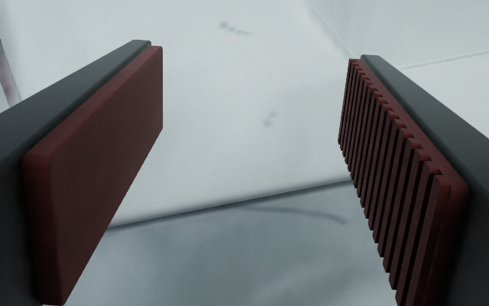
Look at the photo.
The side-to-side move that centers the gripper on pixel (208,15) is 18 millimetres to the left.
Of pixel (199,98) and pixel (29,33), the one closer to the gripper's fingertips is pixel (199,98).
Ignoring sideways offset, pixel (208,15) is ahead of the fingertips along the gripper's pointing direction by 65 millimetres.
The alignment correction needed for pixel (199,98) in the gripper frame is 19 millimetres to the left and 14 millimetres down.
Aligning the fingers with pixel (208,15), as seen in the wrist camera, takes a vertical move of 11 millimetres up.
